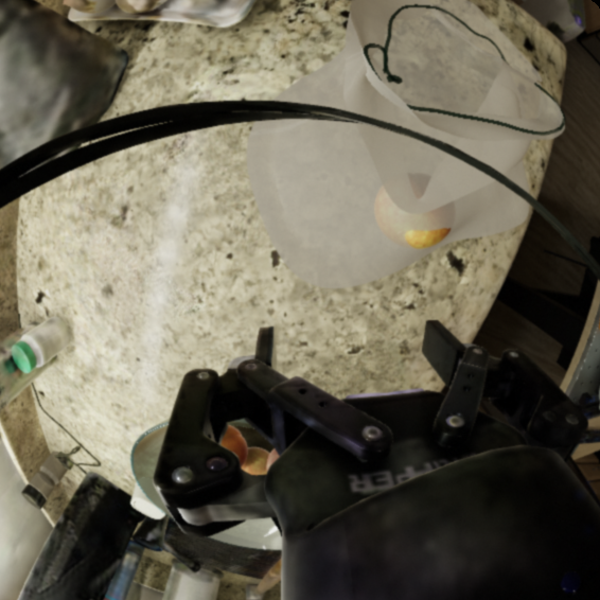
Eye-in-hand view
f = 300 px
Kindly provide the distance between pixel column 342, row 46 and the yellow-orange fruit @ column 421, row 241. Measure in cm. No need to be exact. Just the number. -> 21
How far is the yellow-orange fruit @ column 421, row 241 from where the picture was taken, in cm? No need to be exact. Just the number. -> 22
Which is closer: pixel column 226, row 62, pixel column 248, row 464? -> pixel column 226, row 62
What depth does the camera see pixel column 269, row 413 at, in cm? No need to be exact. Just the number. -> 12
